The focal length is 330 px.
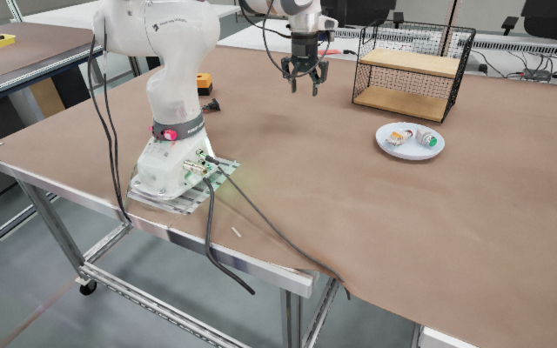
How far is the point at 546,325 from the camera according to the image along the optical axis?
51.8cm

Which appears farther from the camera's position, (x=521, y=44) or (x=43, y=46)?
(x=43, y=46)

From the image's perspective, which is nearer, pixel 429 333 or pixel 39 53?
pixel 429 333

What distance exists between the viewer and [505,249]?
64.0 centimetres

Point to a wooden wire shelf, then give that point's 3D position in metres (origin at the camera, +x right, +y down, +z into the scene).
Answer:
(429, 63), at (0.466, -0.340, 1.018)

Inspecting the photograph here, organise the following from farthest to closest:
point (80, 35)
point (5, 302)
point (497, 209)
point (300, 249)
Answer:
point (80, 35)
point (5, 302)
point (497, 209)
point (300, 249)

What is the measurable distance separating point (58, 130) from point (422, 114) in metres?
1.19

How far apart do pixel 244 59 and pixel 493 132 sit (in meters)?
1.12

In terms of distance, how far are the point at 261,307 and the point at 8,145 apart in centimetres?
105.9

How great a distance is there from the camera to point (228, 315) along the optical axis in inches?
52.96

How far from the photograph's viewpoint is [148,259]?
5.209 feet

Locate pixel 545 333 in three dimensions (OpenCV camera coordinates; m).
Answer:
(0.411, 0.246, 0.509)

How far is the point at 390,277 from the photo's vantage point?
0.60 metres

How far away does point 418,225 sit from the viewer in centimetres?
69.7

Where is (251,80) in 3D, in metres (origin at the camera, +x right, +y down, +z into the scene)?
(-0.112, -0.395, 1.391)

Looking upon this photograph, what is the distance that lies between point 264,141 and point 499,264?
0.65 m

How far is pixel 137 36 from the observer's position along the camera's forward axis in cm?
63.4

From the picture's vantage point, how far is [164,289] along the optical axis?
57.23 inches
